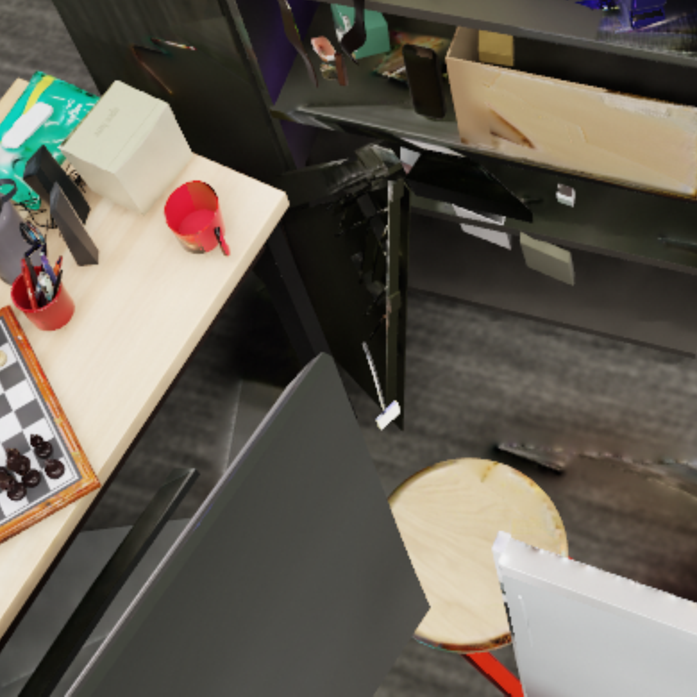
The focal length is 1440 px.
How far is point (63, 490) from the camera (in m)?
2.220
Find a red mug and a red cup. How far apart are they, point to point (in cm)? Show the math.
Red mug: at (195, 215), depth ≈ 243.0 cm
Red cup: at (47, 320), depth ≈ 234.4 cm
Gap across the image ≈ 29.3 cm
Depth gap = 243.0 - 234.4 = 8.6 cm
Total distance = √(gap across the image² + depth gap²) = √(29.3² + 8.6²) = 30.5 cm
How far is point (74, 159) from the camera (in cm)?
237.3
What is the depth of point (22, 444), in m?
2.270
